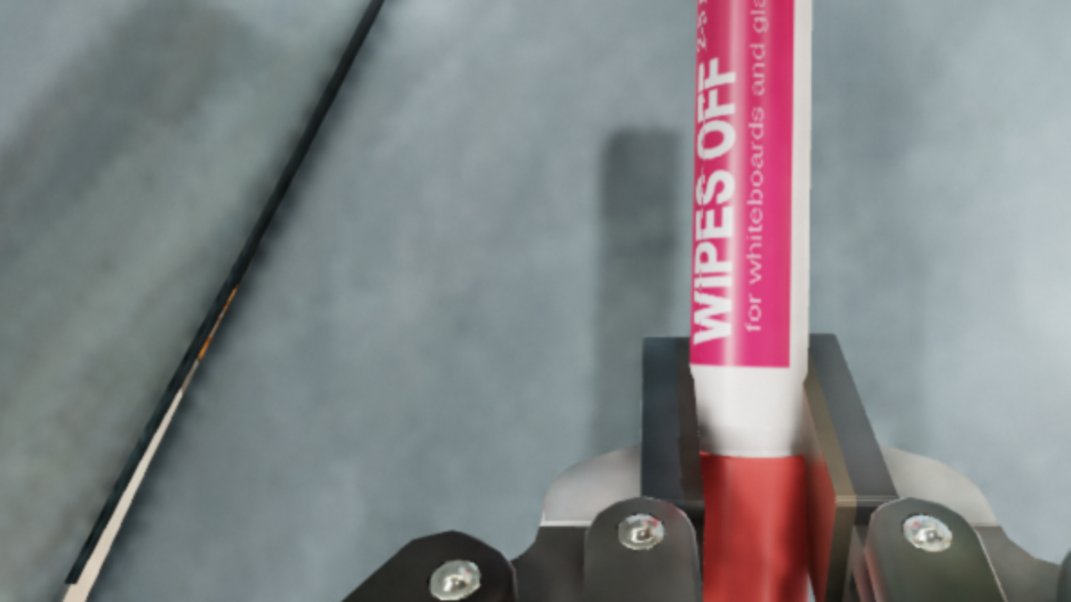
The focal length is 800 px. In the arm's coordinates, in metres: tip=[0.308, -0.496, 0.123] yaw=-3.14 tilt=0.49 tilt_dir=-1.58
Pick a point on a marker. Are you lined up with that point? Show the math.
Marker: pixel (756, 42)
Where the gripper would land: (708, 351)
Offset right in the image ≈ 0.001 m
Offset up in the image ≈ 0.051 m
Image right, in the arm's axes = (cos(yaw), sin(yaw)) = (cos(-3.14), sin(-3.14)) = (-1.000, -0.002)
Image up, in the arm's axes = (-sin(yaw), cos(yaw)) = (0.002, -1.000)
Move = offset right × image right + offset up × image up = 0.001 × (-1.000, -0.002) + 0.051 × (0.002, -1.000) = (-0.001, -0.051) m
New position = tip + move = (0.308, -0.496) + (-0.001, -0.051) = (0.307, -0.547) m
Distance to move = √((-0.001)² + (-0.051)²) = 0.051 m
Lined up (within 0.02 m)? 0.051 ≥ 0.02, so no
